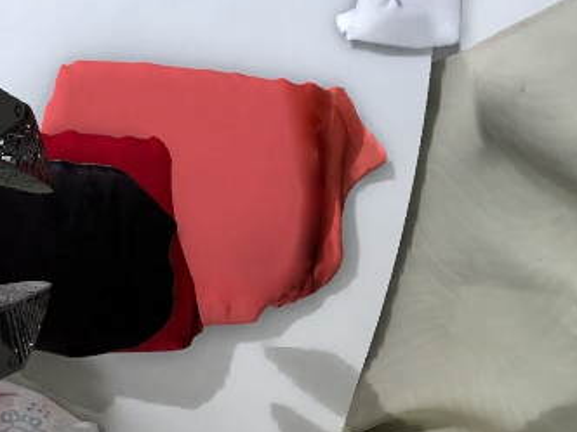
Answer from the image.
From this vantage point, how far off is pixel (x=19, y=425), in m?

Estimated at 0.274 metres.

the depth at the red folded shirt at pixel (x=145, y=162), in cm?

The red folded shirt at pixel (x=145, y=162) sits about 25.7 centimetres away.

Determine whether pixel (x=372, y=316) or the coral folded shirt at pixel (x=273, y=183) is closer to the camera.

The coral folded shirt at pixel (x=273, y=183) sits closer.

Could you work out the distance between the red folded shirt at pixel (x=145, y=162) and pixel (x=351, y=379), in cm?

About 25.1 centimetres apart.

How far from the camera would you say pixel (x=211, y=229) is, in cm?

It's roughly 27.9 centimetres from the lens.

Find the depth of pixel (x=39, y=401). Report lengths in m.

Estimated at 0.279 metres.

